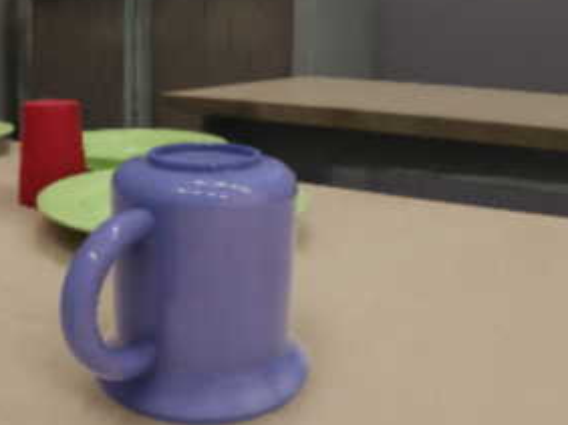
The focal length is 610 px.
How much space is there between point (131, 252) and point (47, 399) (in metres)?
0.046

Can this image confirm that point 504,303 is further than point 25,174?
No

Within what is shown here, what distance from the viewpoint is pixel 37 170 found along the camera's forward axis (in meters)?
0.298

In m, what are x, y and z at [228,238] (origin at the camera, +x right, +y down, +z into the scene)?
(-0.012, 0.006, 0.134)

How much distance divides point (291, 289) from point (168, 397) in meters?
0.041

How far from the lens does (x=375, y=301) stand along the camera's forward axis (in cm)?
21.6

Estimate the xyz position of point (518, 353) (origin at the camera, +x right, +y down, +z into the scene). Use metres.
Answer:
(0.073, 0.045, 0.178)

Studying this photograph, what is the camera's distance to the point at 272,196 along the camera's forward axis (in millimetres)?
138

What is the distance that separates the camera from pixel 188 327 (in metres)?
0.138

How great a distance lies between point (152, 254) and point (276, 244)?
2.9 cm

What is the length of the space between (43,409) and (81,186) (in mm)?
173

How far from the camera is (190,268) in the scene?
13.4 centimetres

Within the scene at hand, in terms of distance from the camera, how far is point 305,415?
0.147 meters

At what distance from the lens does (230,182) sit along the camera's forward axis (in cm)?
13.4

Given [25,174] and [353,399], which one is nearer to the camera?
[353,399]

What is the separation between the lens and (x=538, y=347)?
0.593 ft
